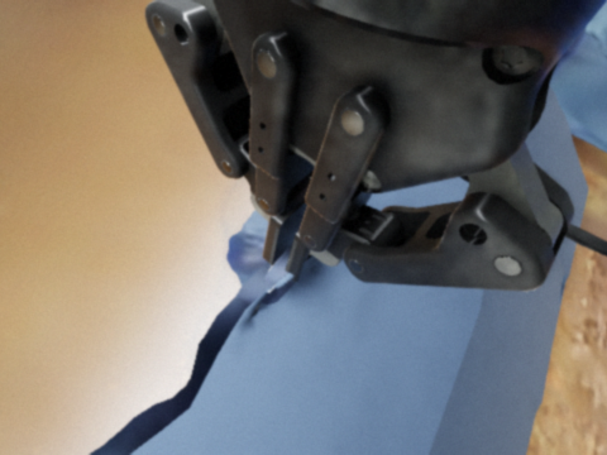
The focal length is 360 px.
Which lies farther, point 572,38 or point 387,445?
point 387,445

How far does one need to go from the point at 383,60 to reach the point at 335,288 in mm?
132

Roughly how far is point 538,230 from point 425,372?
155mm

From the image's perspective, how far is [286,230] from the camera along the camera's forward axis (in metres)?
0.148

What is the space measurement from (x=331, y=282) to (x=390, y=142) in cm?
11.4

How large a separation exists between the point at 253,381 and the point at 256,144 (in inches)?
4.15

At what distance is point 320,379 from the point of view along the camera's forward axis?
17.4cm

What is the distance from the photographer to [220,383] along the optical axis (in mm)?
151

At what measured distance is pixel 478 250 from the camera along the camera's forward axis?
0.268 feet

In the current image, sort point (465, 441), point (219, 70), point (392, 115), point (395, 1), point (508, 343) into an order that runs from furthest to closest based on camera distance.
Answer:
point (508, 343) > point (465, 441) > point (219, 70) > point (392, 115) > point (395, 1)

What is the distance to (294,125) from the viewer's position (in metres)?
0.100

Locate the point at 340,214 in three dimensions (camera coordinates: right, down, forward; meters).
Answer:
(0.011, -0.004, 0.104)

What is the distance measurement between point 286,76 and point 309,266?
9.6 cm

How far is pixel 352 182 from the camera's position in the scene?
90mm

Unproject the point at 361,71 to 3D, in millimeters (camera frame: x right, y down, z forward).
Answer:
(12, -33, 76)

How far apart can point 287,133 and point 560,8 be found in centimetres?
6.5

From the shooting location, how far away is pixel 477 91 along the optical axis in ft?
0.210

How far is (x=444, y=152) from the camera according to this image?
75 millimetres

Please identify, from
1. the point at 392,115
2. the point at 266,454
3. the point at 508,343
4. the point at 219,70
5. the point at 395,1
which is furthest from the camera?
the point at 508,343

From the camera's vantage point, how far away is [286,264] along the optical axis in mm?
163

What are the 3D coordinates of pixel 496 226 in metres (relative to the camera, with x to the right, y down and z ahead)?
(0.040, 0.000, 0.076)

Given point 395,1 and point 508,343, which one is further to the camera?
point 508,343
